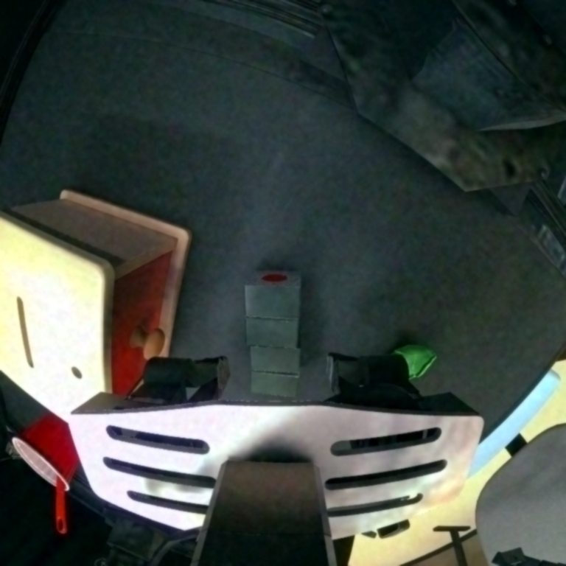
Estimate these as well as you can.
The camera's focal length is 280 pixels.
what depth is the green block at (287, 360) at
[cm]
approx. 19.9 cm
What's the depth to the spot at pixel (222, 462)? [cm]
approx. 7.3 cm
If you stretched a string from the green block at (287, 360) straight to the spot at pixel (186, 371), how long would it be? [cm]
approx. 9.5 cm
